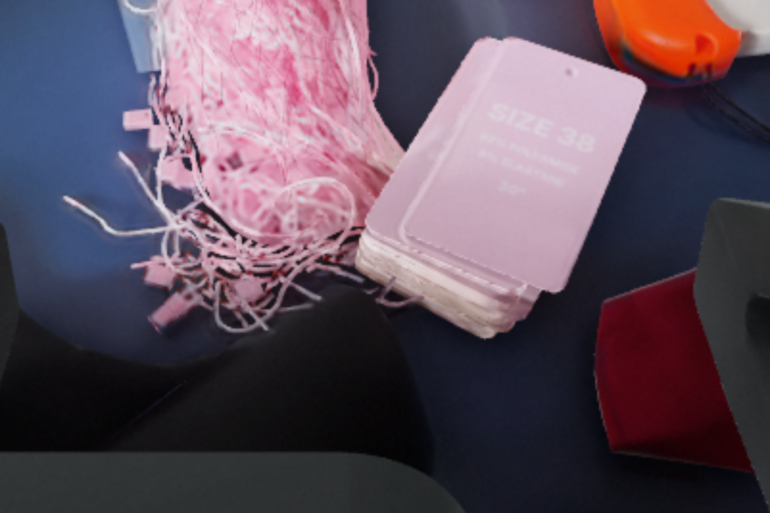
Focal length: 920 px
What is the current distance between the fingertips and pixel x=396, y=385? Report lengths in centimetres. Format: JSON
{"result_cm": 13.1}
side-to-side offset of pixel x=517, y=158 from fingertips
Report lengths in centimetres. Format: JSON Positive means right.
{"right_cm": 5.0}
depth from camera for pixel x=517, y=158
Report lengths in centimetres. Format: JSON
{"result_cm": 27.2}
